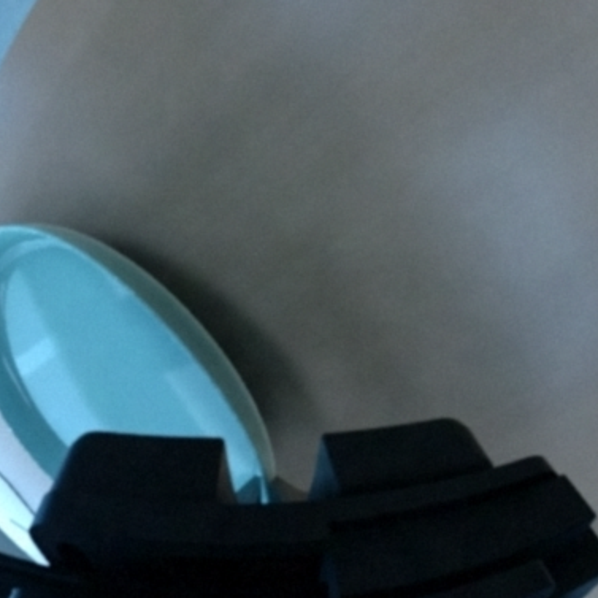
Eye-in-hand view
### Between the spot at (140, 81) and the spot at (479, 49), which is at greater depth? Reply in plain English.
The spot at (140, 81) is farther.

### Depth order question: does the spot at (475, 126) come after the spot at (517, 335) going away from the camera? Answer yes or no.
no

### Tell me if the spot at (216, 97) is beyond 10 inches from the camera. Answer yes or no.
no

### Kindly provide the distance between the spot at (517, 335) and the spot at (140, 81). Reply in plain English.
It comes to 6.1 inches.

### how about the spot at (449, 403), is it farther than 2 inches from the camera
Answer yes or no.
yes

